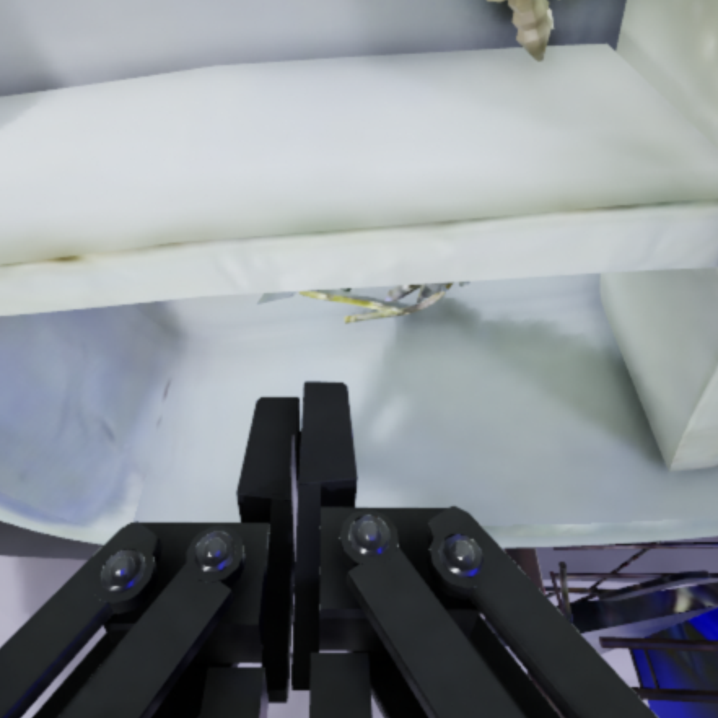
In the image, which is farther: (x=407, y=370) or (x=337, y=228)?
(x=407, y=370)

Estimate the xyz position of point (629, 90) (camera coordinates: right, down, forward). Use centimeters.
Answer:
(4.4, -4.4, 7.5)

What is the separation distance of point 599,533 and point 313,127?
121mm

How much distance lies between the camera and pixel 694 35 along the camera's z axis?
0.216 feet

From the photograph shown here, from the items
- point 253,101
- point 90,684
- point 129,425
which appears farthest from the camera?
point 129,425

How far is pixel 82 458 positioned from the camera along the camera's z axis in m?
0.13

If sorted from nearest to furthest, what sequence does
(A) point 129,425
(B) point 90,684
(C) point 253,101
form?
(B) point 90,684 → (C) point 253,101 → (A) point 129,425

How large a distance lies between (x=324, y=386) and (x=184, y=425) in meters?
0.08

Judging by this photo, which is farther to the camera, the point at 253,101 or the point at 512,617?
the point at 253,101

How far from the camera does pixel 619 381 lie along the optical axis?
0.14m

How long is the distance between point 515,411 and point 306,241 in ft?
0.33

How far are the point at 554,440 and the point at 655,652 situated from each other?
0.32m

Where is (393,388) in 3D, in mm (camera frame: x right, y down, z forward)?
(10, 8, 146)

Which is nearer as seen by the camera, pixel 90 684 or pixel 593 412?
pixel 90 684

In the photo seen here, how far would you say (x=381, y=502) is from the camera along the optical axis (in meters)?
0.14

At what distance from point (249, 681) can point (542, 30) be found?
0.10 meters

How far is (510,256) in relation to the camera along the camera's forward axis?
0.07m

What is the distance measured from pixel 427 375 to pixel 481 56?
8.7cm

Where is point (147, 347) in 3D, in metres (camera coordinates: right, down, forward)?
(-0.066, -0.004, 0.144)

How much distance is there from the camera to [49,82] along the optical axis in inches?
3.27

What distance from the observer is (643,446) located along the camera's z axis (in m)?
0.14

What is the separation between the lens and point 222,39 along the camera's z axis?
0.261 feet

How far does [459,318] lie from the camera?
150 mm
